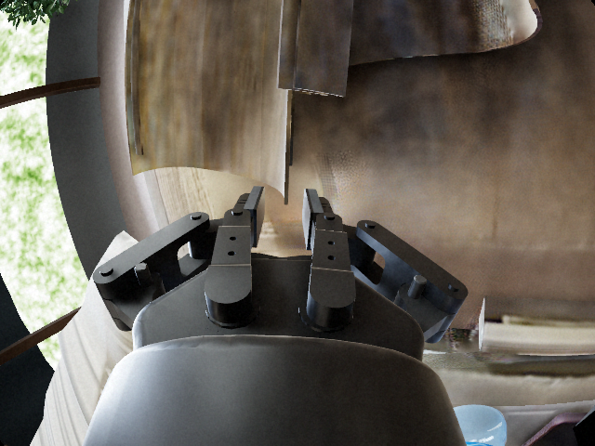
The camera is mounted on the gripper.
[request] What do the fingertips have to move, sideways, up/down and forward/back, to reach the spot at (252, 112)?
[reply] The move is 2.8 cm to the left, 5.2 cm up and 8.2 cm forward.
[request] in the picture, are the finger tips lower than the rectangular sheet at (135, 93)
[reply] Yes.
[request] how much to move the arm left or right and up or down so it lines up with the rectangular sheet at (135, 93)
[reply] You'd go 15.1 cm to the left and 8.6 cm up.
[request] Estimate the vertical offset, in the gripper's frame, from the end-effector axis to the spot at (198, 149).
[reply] Move 1.6 cm up.
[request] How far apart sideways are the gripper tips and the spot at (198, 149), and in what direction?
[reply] Roughly 9.4 cm to the left.
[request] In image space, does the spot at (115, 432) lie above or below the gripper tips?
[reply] In the photo, the spot at (115, 432) is below the gripper tips.
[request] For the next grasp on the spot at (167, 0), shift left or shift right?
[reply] My answer: left.
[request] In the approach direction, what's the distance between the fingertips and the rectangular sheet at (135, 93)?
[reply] I'd say 9.6 cm.
